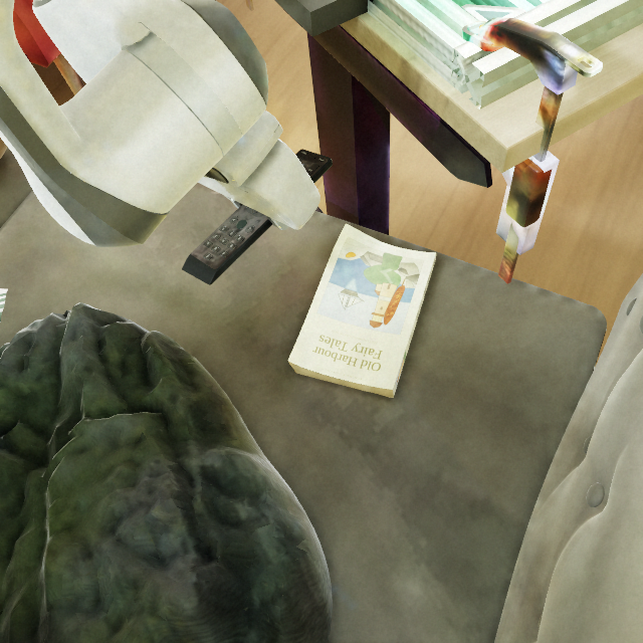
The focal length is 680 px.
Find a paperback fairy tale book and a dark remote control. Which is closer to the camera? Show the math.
Paperback fairy tale book: pixel (358, 329), depth ≈ 80.2 cm
Dark remote control: pixel (226, 253), depth ≈ 66.6 cm
Comparison: 66.6 < 80.2
Closer to the camera: dark remote control
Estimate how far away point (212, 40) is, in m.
0.435
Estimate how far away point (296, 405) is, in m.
0.774
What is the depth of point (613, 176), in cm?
150.0
